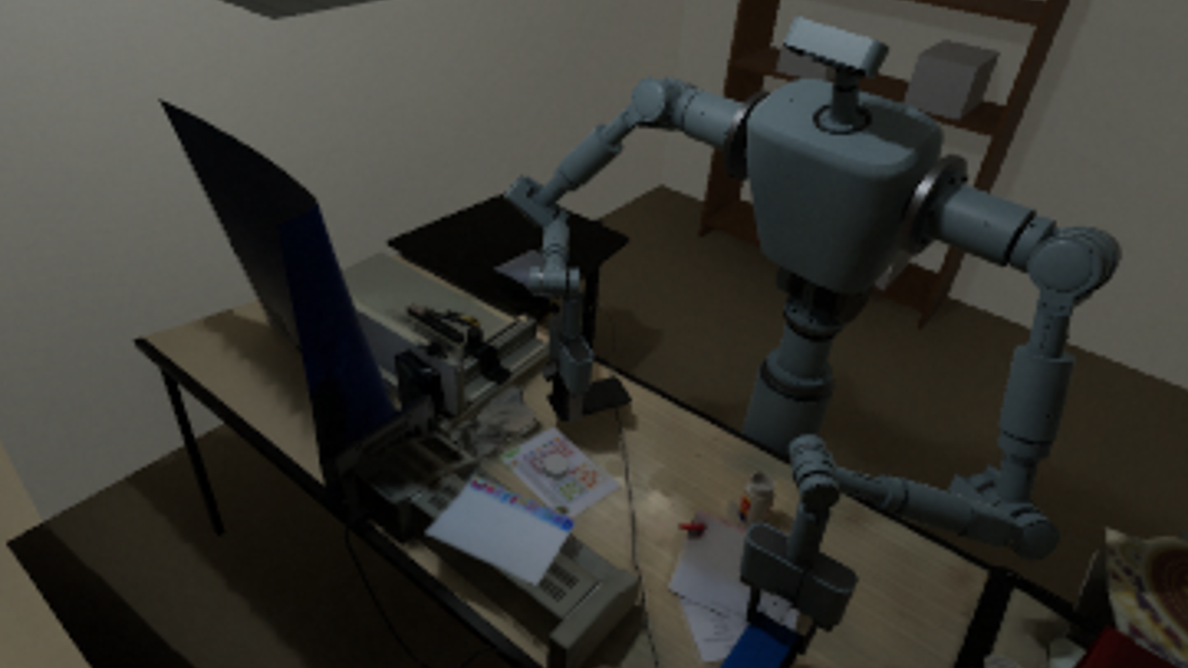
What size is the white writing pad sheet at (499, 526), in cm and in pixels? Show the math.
True size ≈ 21.0 cm
Endpoints: (450, 503), (555, 553)
Size in the image = sqrt((555 - 450)^2 + (553 - 503)^2) = 116 px
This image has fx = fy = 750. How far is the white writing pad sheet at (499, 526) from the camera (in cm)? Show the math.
Depth = focal length * true size / size in the image = 750 * 21.0 / 116 = 135.8 cm
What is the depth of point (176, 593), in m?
2.062
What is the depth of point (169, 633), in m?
1.969
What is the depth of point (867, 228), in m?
1.206
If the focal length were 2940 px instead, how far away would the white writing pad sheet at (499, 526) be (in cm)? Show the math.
Depth = focal length * true size / size in the image = 2940 * 21.0 / 116 = 532.2 cm
